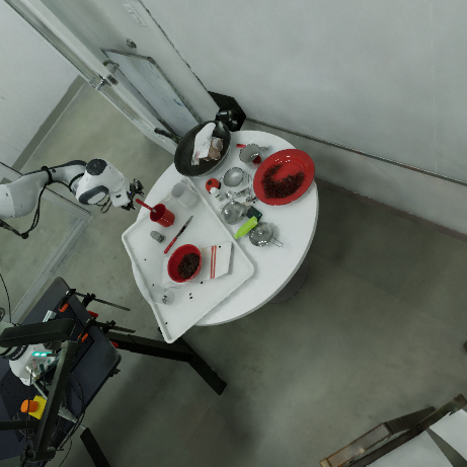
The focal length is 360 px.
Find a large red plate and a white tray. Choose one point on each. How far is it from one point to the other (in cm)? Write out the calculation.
Large red plate: pixel (298, 158), depth ≈ 143.9 cm
White tray: pixel (181, 315), depth ≈ 142.4 cm
Difference across the image ≈ 78.0 cm
Depth difference = 143.9 − 142.4 = 1.5 cm
Total distance = √(difference across the image² + depth difference²) = √(78.0² + 1.5²) = 78.0 cm
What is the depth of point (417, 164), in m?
1.349
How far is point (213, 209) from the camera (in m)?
1.571
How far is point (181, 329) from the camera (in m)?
1.398
